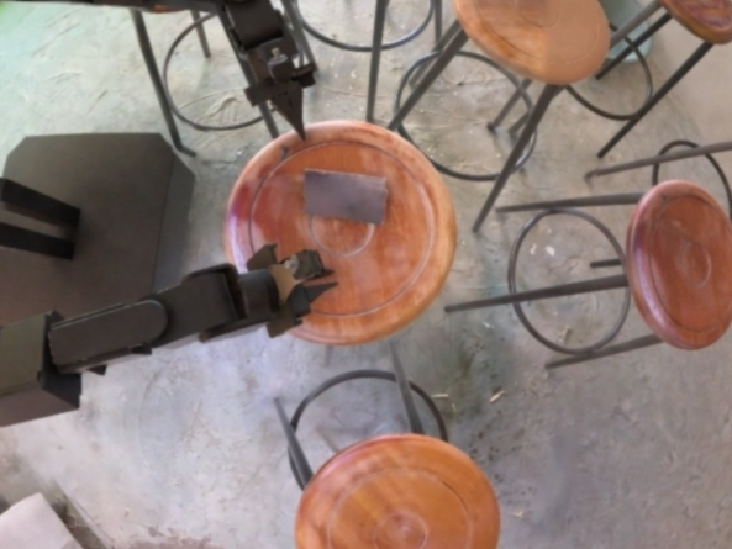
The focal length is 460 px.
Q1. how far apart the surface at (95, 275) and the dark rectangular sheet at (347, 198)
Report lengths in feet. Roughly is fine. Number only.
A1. 3

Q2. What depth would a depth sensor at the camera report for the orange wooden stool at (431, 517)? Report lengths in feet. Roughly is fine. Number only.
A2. 2

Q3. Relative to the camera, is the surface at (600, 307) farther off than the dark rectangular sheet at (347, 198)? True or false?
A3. True

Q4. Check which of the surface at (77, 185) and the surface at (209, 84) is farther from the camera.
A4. surface at (209, 84)

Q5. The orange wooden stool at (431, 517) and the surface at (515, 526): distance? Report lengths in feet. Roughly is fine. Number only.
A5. 3

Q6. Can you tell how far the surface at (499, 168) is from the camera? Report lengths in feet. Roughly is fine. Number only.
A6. 5

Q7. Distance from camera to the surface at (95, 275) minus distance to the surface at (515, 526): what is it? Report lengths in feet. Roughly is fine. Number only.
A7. -1

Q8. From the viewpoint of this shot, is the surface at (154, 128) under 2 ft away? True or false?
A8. False

